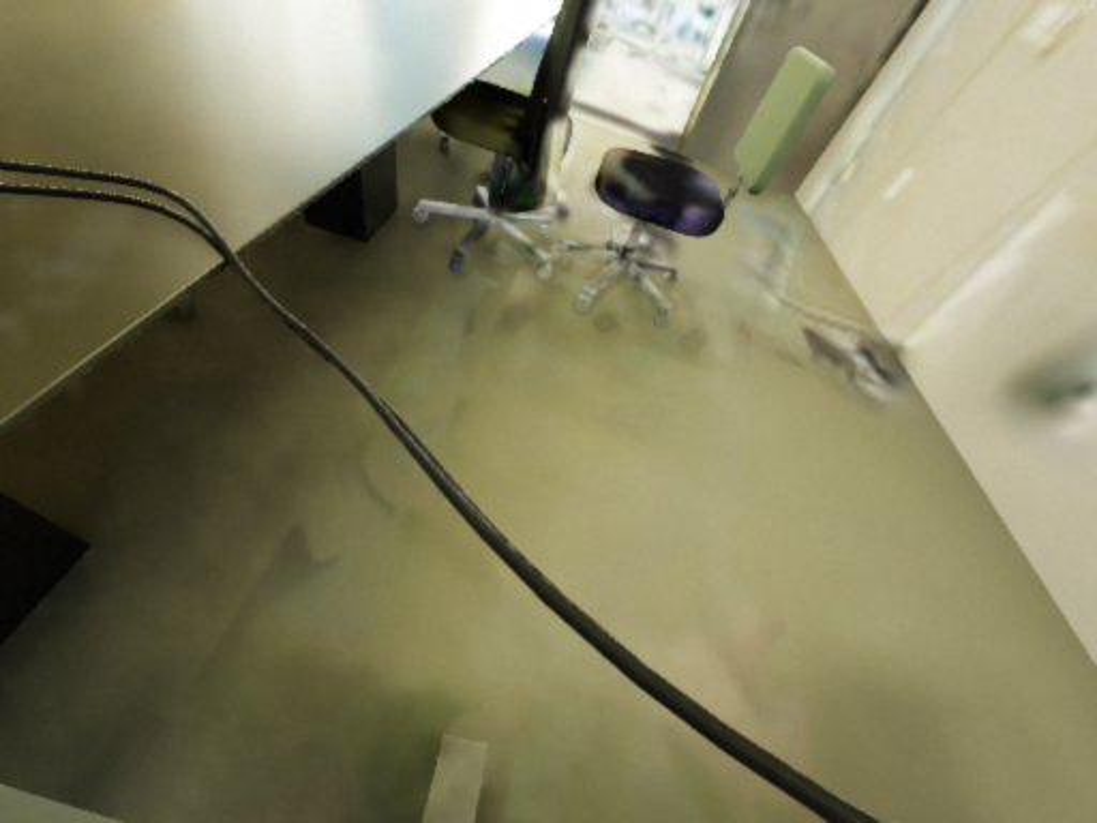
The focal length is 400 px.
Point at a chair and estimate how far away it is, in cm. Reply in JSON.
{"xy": [506, 125], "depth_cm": 125.3}
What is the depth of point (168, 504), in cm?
80.2
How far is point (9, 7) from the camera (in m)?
0.368
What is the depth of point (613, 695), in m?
0.794
